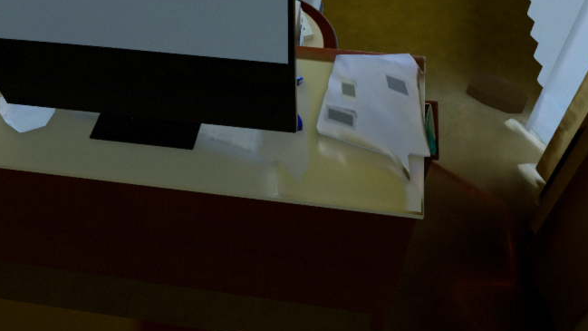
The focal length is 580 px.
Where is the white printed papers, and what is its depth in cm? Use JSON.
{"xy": [384, 124], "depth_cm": 144.7}
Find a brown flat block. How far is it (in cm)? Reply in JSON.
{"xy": [497, 97], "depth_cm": 244.9}
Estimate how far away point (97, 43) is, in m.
1.218
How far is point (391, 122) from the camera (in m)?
1.450
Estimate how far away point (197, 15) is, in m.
1.108
